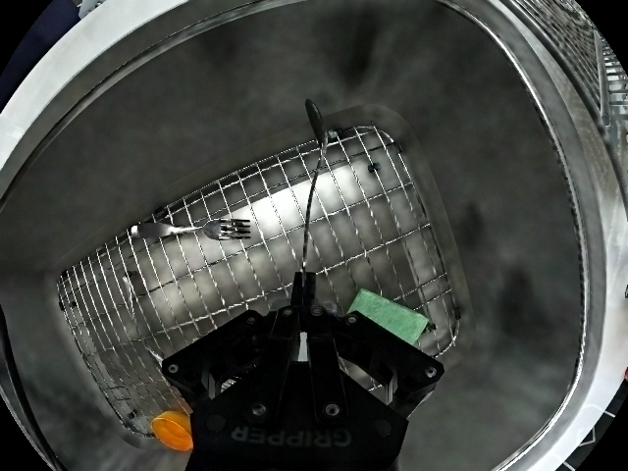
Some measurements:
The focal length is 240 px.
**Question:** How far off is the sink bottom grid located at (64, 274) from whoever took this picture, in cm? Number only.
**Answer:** 26.8

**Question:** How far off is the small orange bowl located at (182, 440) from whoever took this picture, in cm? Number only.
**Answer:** 26.3

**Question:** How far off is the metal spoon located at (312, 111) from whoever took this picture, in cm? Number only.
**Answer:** 18.4

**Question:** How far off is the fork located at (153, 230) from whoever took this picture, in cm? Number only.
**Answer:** 27.5

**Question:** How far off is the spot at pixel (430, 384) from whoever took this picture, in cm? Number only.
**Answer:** 7.8

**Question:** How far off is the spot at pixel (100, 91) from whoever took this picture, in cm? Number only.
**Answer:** 9.3

